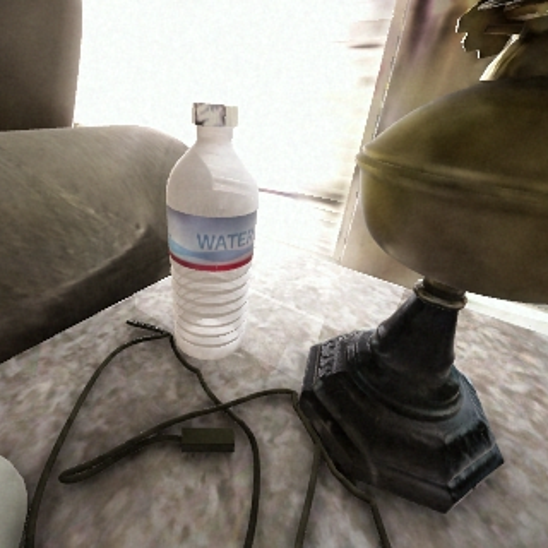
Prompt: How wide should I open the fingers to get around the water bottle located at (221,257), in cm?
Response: 6.2 cm.

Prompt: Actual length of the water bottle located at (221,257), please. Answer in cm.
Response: 17.3 cm.

